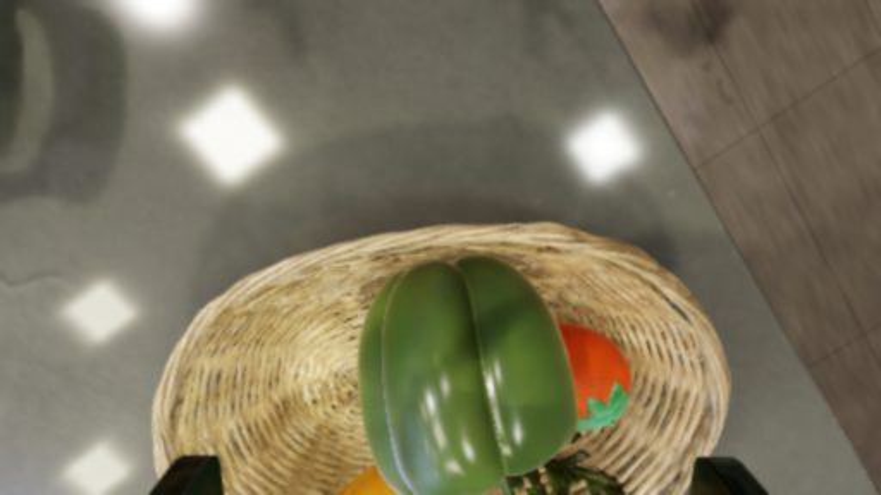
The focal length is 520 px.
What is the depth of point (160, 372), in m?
0.259
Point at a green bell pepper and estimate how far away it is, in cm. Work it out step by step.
Pixel: (482, 354)
Edges: (359, 397), (569, 360)
Span in the image = sqrt((569 - 359)**2 + (397 - 360)**2) = 213 px
Real span ~ 7.7 cm
Distance from the camera = focal length * real span / span in the image = 520 * 7.7 / 213 = 18.8 cm
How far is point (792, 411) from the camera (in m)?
0.277
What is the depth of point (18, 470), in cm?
26.9
